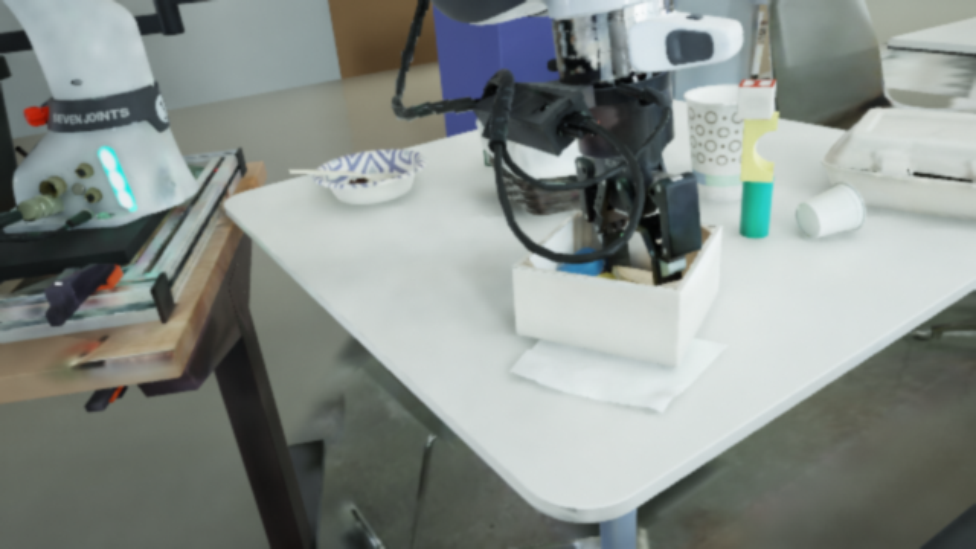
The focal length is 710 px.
* **the white paper at <609, 371> camera depth (millimeters):** 522
* **estimated width of the small white container at <834, 208> (millimeters):** 41
* **more distant: the wooden box at <619, 322> or the green block at <758, 202>:** green block
